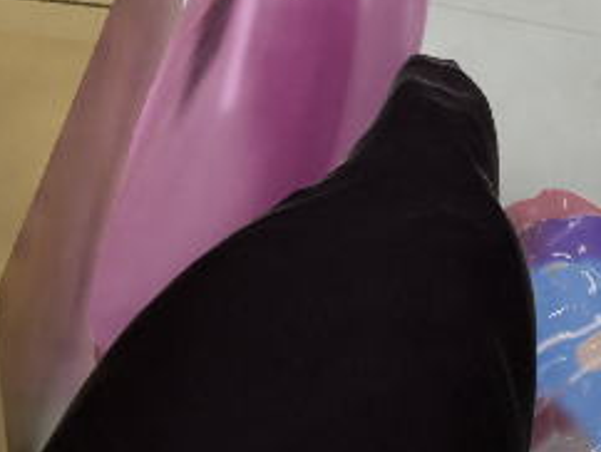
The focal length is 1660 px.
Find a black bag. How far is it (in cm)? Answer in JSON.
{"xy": [338, 356], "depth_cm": 80.0}
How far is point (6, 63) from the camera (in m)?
0.784
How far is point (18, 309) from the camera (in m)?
0.739
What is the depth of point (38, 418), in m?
0.829
